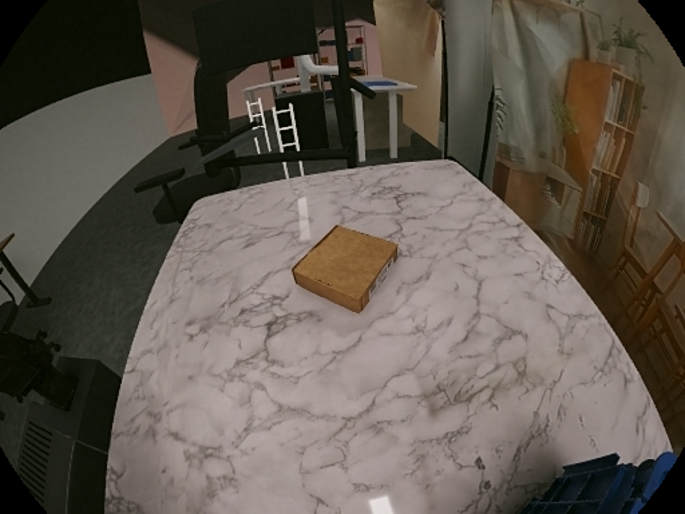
Depth to the spot at 305,511, please.
roughly 6.4 inches

Depth to the spot at 414,502, please.
roughly 6.4 inches

Depth to the flat brown cardboard package at 364,259, please.
roughly 13.9 inches

